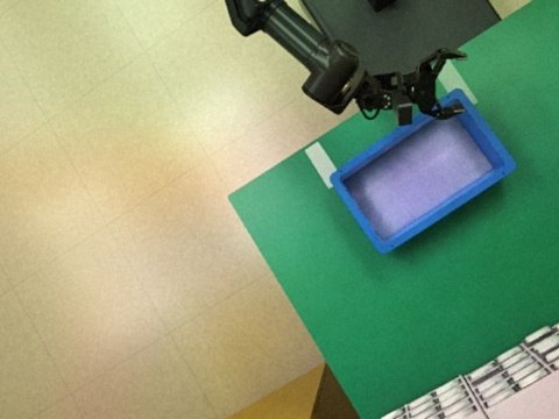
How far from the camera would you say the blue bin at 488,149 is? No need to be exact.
1.2 m
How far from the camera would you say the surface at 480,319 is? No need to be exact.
1.2 m
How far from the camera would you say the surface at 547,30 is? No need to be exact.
1.2 m
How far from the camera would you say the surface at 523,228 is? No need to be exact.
1.2 m
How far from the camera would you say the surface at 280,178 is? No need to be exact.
1.3 m
